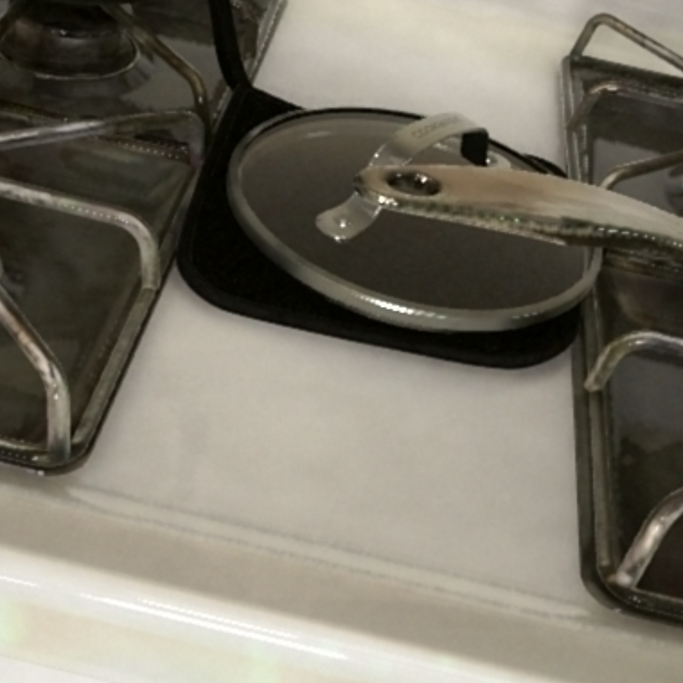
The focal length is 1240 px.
How much further away from here is the surface at (74, 63) than the surface at (148, 437) (meters)?
=> 0.224 m
How much further away from here is the surface at (444, 329) than the surface at (227, 541) (meters)?
=> 0.115 m
How much further away from here is the surface at (631, 434) than the surface at (96, 387) (meters)?
=> 0.072 m
